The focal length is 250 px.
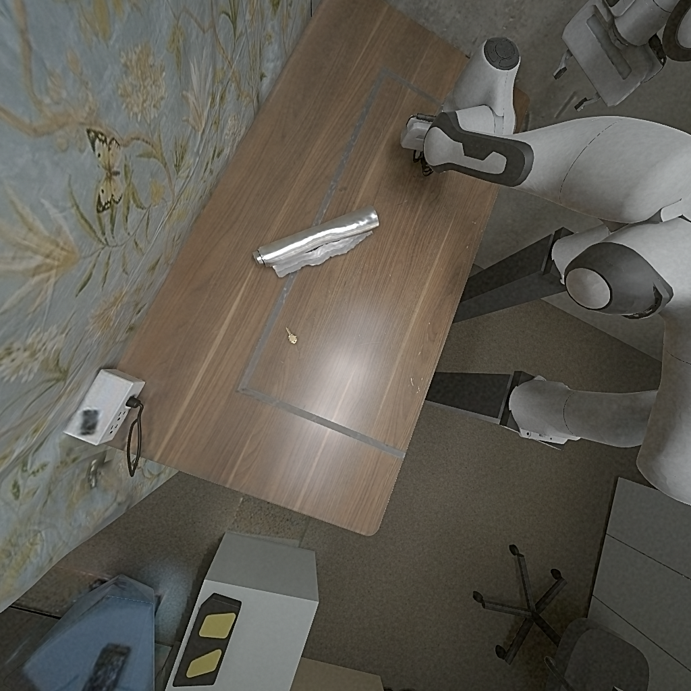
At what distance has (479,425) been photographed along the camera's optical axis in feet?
5.518

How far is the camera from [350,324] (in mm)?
679

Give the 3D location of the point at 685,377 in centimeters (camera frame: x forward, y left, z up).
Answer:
(34.9, -47.4, -4.5)

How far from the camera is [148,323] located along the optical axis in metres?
0.591

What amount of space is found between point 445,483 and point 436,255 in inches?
58.43

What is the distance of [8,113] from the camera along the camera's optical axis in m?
0.199

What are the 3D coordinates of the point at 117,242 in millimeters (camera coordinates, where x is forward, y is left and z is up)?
(354, 322, 145)

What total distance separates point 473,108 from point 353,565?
2.009 m

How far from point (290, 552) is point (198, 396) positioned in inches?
49.57

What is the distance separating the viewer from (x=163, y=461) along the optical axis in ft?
1.877

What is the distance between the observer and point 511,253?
1.549 m

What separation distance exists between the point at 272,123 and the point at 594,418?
1.066m

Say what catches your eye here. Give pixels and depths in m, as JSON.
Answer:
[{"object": "white power strip box", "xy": [101, 427], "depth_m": 0.516}, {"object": "silver aluminum foil roll", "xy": [358, 224], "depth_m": 0.657}]

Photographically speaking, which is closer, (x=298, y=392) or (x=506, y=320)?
(x=298, y=392)

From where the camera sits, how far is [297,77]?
714mm

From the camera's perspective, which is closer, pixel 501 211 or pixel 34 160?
pixel 34 160

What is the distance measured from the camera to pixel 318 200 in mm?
693

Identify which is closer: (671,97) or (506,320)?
(671,97)
